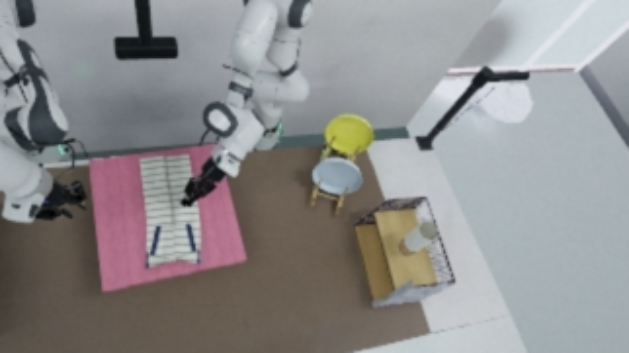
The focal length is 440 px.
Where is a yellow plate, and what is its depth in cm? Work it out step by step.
Position in the image: (346, 143)
Edge pixels: (324, 134), (372, 134)
Apparent size = 372 - 324 = 48 px
Physical size ≈ 18.2 cm
Depth = focal length · physical size / apparent size = 440 · 18.2 / 48 = 166.8 cm
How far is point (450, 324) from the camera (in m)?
1.566
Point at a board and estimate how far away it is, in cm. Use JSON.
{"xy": [122, 268], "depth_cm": 132.8}
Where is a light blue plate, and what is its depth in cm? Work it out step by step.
Position in the image: (336, 178)
Edge pixels: (313, 176), (360, 176)
Apparent size = 360 - 313 = 47 px
Physical size ≈ 17.9 cm
Depth = focal length · physical size / apparent size = 440 · 17.9 / 47 = 167.6 cm
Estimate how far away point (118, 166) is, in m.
1.483
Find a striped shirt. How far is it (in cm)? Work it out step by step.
Position in the image: (159, 190)
Edge pixels: (146, 212), (199, 209)
Apparent size = √((199 - 146)² + (212 - 209)²) = 53 px
Physical size ≈ 16.5 cm
Depth = focal length · physical size / apparent size = 440 · 16.5 / 53 = 137.0 cm
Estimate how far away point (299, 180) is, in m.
1.719
